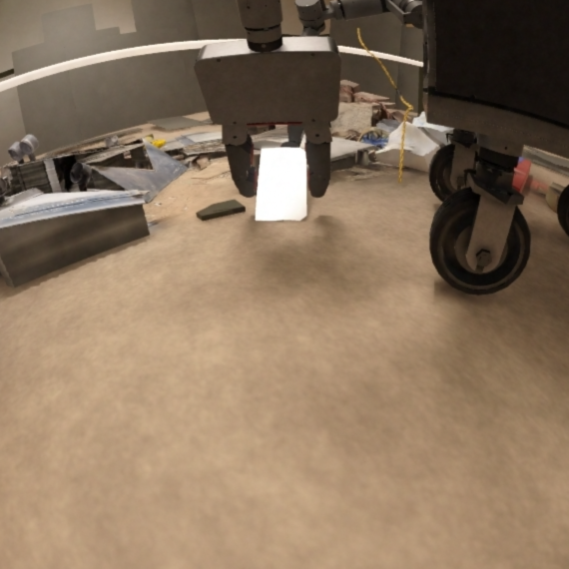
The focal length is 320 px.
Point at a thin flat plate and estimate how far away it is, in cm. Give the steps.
Position in the image: (282, 175)
Endpoints: (258, 184), (306, 184)
Size in pixels = 306 - 258 = 48 px
Physical size: about 9.7 cm
Depth = focal length * physical size / size in pixels = 320 * 9.7 / 48 = 64.7 cm
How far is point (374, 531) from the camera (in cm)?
17.0
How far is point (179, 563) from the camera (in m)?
0.163
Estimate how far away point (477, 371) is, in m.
0.269
